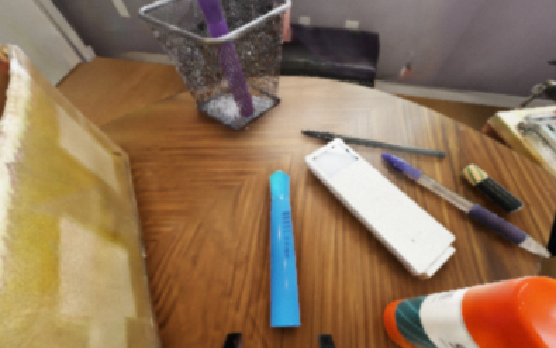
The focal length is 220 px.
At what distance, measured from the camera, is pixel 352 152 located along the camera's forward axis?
0.206 m

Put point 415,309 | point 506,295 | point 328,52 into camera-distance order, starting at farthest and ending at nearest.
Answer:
1. point 328,52
2. point 415,309
3. point 506,295

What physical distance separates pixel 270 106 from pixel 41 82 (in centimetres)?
18.7

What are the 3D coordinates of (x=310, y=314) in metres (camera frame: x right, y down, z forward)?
(0.023, 0.098, 0.147)

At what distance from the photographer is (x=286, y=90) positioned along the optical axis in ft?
0.954

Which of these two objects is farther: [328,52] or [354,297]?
[328,52]

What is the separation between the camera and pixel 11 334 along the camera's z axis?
7.0 cm

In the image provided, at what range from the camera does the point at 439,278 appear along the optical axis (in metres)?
0.155

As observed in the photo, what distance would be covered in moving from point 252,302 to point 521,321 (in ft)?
0.457

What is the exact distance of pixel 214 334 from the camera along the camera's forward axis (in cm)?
14.4

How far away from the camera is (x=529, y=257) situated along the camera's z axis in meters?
0.159

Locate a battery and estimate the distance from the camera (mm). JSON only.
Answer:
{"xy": [507, 203], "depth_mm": 174}

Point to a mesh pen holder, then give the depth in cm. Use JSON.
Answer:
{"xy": [211, 107], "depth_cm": 27.2}

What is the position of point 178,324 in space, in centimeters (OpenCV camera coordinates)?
(-6.8, 10.4, 14.8)

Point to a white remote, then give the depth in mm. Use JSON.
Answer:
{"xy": [332, 165], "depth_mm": 201}

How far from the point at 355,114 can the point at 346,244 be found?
0.519 ft

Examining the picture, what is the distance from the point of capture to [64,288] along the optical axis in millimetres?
93

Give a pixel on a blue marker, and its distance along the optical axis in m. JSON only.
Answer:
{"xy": [280, 290], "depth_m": 0.141}

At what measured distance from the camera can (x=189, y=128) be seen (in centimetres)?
25.8

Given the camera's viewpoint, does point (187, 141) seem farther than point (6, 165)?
Yes

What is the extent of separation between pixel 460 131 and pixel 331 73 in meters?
1.151

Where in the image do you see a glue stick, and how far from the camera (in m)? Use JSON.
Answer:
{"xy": [444, 324], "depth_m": 0.086}
